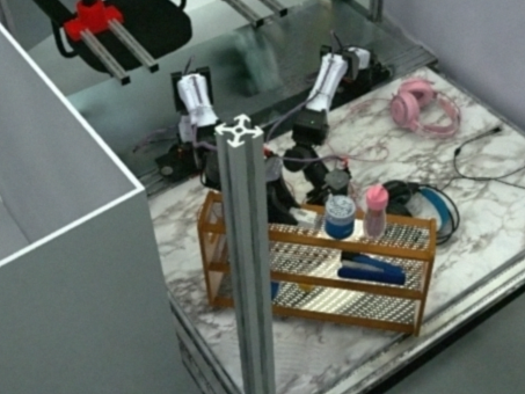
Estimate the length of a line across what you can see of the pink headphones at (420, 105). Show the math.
Actual size ≈ 21.2 cm
Opposite edges: (396, 94), (461, 125)
Size in the image = √((461 - 396)² + (125 - 94)²) = 72 px
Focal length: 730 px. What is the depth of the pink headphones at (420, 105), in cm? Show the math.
Depth = focal length × actual size / size in the image = 730 × 21.2 / 72 = 214.9 cm
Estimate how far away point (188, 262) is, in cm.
182.7
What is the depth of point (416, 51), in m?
2.46
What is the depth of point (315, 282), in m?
1.59
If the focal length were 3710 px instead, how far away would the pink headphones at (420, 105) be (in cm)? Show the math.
Depth = focal length × actual size / size in the image = 3710 × 21.2 / 72 = 1092.4 cm
